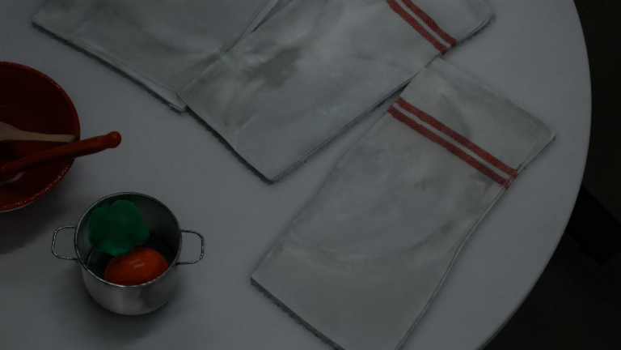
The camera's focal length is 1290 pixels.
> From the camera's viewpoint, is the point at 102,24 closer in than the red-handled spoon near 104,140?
no
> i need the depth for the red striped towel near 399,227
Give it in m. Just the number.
1.23
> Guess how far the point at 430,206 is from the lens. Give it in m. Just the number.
1.25
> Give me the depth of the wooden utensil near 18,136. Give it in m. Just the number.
1.20
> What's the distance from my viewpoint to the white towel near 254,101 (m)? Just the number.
1.28
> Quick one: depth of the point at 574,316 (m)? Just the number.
1.99
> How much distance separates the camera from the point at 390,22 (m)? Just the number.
1.35
